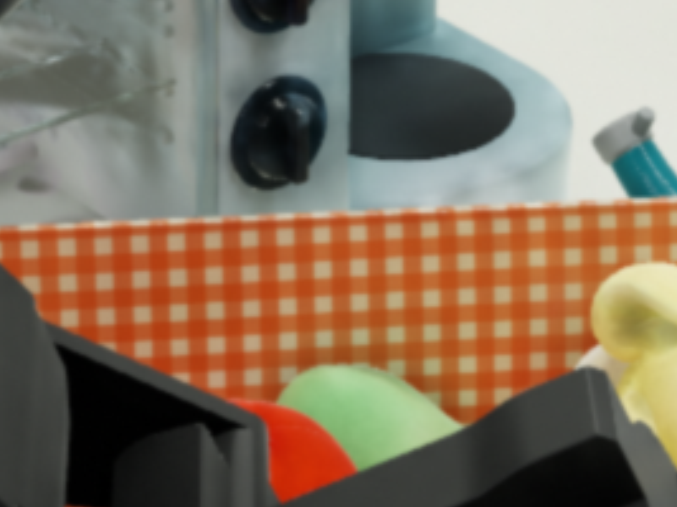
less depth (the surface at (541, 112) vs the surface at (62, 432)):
surface at (62, 432)
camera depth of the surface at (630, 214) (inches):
46.3
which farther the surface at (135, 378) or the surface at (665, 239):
surface at (665, 239)
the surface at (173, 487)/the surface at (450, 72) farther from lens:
surface at (450, 72)
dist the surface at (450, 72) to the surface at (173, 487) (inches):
32.3
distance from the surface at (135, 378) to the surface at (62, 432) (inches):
1.0
